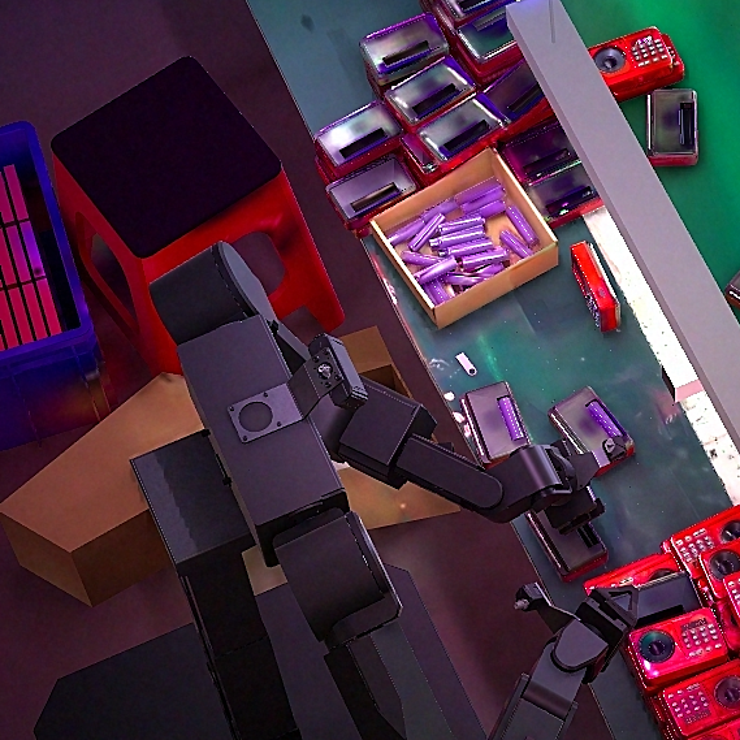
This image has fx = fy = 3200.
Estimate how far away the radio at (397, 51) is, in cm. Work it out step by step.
Real size ≈ 11.5 cm
Edges: (366, 64), (442, 33)
Size in the image = √((442 - 366)² + (64 - 33)²) = 82 px
Depth = focal length × real size / size in the image = 3200 × 11.5 / 82 = 448.8 cm
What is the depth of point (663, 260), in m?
2.935
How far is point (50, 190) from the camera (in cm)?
510.1
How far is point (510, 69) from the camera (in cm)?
452.6
